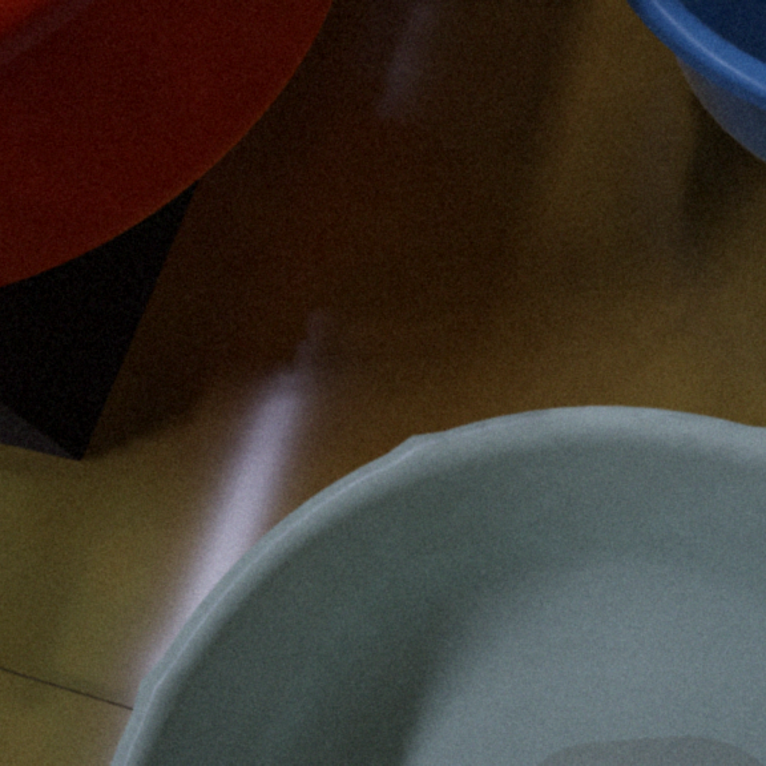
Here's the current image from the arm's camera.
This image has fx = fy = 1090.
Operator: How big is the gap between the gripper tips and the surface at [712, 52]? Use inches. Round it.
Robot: Roughly 16 inches.
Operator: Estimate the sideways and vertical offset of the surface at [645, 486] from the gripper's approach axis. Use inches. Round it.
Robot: 3 inches to the right / 4 inches down.
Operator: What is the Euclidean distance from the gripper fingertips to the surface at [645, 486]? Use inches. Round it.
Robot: Roughly 12 inches.
